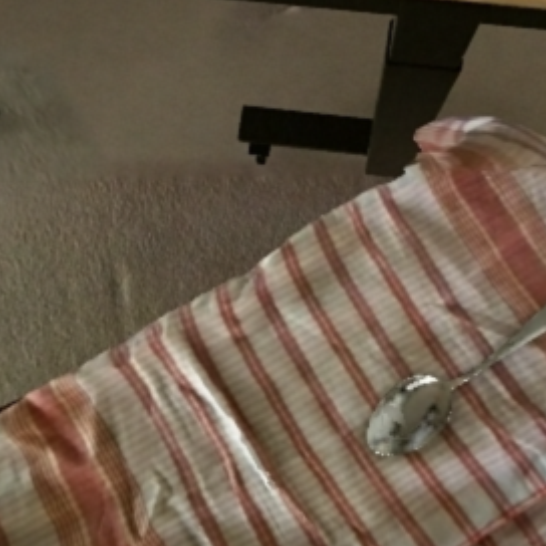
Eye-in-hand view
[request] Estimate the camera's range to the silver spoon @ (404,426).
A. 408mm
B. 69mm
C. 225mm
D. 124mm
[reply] A.
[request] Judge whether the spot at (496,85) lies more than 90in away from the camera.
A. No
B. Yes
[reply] A.
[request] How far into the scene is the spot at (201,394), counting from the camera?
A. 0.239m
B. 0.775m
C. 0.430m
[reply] C.
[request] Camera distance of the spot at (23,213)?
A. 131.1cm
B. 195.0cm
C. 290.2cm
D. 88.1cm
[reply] A.
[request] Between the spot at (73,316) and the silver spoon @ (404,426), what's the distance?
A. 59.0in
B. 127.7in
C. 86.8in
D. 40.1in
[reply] D.
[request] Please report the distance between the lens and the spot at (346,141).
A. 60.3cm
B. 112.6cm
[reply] B.
